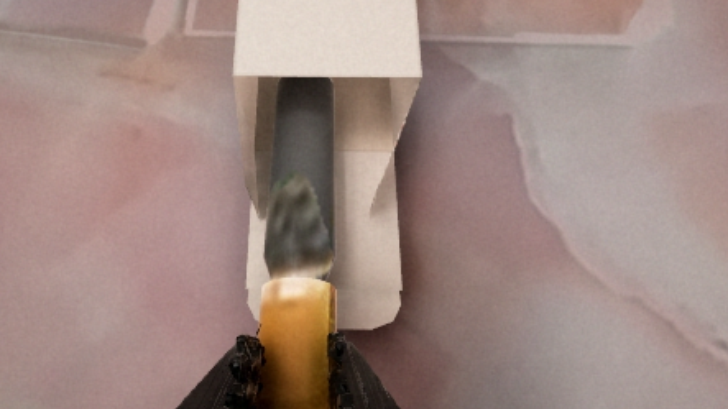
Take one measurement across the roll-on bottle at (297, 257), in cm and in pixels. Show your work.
Physical size ≈ 1.6 cm
Opposite edges: (263, 257), (335, 258)
Apparent size = sqrt((335 - 263)^2 + (258 - 257)^2) = 72 px
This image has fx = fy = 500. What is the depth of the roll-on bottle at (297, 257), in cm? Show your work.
Depth = focal length * physical size / apparent size = 500 * 1.6 / 72 = 11.1 cm
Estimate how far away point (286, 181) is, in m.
0.11
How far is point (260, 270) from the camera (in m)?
0.13
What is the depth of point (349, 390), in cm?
7.1
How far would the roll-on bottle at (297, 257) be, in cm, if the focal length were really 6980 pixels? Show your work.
Depth = focal length * physical size / apparent size = 6980 * 1.6 / 72 = 155.1 cm
